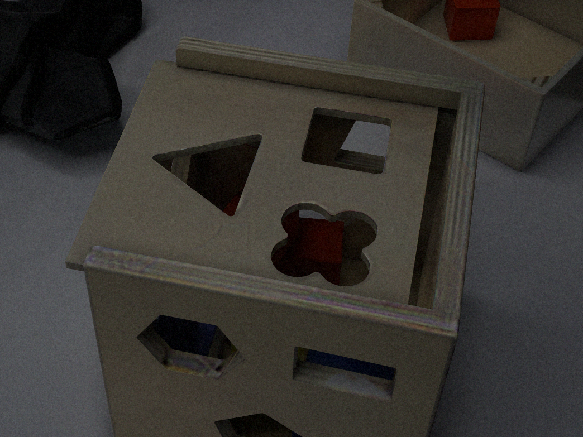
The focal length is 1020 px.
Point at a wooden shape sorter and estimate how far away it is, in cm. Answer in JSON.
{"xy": [125, 245], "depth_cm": 40.1}
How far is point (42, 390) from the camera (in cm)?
51.0
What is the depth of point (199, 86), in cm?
46.3
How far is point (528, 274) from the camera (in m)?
0.556
